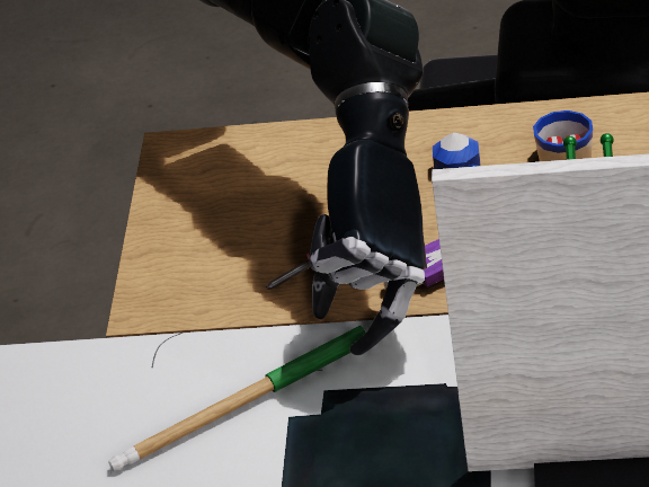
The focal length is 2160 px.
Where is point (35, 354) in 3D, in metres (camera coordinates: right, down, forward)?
(-0.224, 0.086, 1.675)

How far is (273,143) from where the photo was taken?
72.92 inches

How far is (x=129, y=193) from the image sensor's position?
3.114 m

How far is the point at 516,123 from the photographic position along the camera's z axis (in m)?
1.829

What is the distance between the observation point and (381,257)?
1.543 meters

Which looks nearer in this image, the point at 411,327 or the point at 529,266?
the point at 529,266

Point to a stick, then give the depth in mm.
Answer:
[272, 378], 1595 mm

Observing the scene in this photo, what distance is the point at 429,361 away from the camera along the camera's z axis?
160.9 centimetres

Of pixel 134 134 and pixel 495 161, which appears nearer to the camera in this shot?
pixel 495 161

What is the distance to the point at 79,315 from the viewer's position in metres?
2.912

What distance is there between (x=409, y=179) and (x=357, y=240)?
84 mm

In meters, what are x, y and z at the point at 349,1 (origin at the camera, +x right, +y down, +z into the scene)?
(0.019, -0.180, 1.612)

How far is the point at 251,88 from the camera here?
328.4 cm

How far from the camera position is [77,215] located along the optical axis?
10.132 feet

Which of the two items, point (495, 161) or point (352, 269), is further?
point (495, 161)

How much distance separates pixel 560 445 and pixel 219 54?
77.33 inches

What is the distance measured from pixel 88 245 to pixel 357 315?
1.417m

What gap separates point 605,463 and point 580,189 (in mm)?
234
